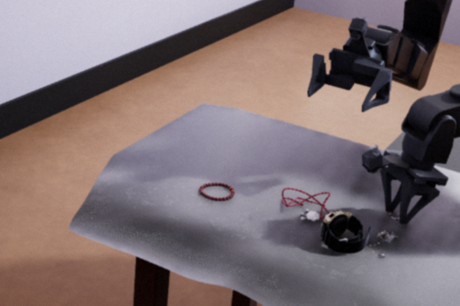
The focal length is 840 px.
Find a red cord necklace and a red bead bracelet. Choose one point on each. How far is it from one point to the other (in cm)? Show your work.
Red cord necklace: at (315, 216), depth ≈ 138.1 cm
Red bead bracelet: at (214, 184), depth ≈ 145.8 cm
Difference in the image plane ≈ 17.6 cm
Depth difference = 145.8 - 138.1 = 7.7 cm
Straight-line distance = sqrt(difference in the image plane^2 + depth difference^2) = sqrt(17.6^2 + 7.7^2) = 19.2 cm
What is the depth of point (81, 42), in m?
2.817
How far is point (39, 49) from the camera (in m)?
2.638
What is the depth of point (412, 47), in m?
1.735
